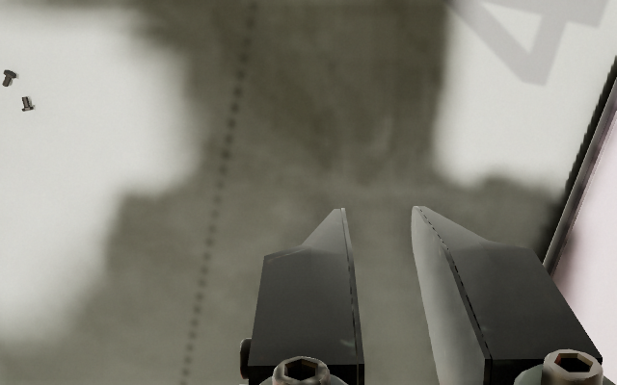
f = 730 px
Input: what depth is point [408, 327] at
Round it.
Output: 16 centimeters
Input: what depth is point [154, 189] at
Round it.
Output: 15 centimeters
Input: Say how far point [370, 8] is from point [62, 245]. Round it.
Output: 8 centimeters
Input: how far away is point [62, 245] from the camera in this shot
Round it.
Output: 16 centimeters
Input: From point [408, 327], how far is point [227, 180]? Round it.
Output: 5 centimeters
